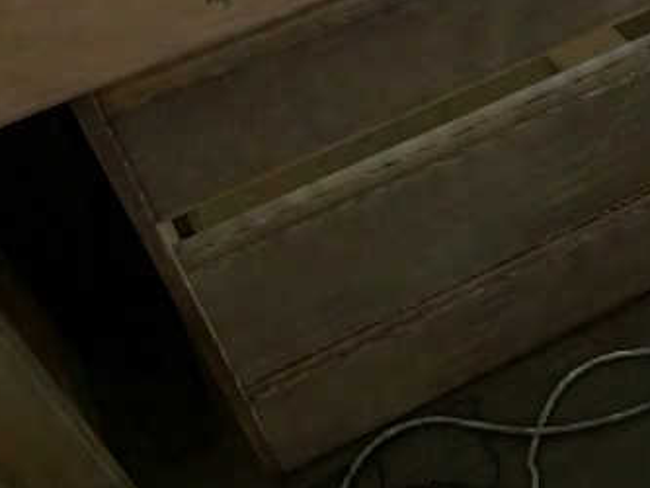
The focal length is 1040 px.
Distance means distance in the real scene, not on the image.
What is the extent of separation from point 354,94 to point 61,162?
307 millimetres

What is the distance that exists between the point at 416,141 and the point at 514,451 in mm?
504

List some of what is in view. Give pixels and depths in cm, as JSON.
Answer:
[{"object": "drawer", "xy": [309, 416], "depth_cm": 136.9}]

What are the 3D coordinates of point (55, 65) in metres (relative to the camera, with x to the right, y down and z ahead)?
(-0.181, -0.121, 0.723)

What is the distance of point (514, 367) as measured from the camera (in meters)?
1.470

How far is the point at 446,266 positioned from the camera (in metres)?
1.261

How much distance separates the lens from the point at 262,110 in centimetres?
98.7

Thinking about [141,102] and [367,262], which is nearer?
[141,102]

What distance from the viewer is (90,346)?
1273 mm

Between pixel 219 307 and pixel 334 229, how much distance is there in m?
0.150

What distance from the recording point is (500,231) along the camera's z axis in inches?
49.45

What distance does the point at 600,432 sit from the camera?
1.379 meters

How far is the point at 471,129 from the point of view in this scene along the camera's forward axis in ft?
3.707

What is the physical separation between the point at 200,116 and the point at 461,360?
616 millimetres

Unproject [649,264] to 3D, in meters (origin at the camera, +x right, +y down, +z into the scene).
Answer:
(0.462, 0.030, 1.451)

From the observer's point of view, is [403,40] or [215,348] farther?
[215,348]

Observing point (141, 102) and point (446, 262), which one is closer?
point (141, 102)

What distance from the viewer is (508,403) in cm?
143.7
